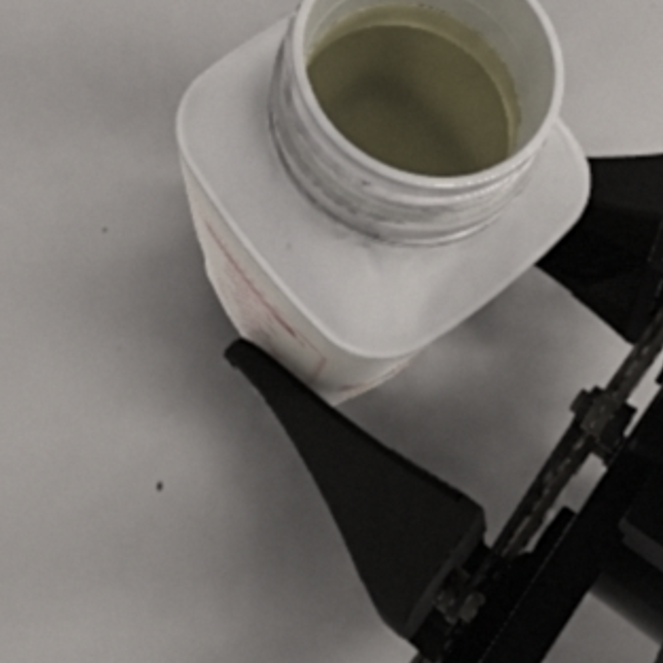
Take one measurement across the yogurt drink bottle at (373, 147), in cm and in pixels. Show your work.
Physical size ≈ 5.6 cm
Edges: (274, 23), (493, 297)
Size in the image = √((493 - 274)² + (297 - 23)²) = 351 px
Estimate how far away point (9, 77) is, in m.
0.21
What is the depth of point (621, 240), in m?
0.15
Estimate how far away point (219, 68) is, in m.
0.11
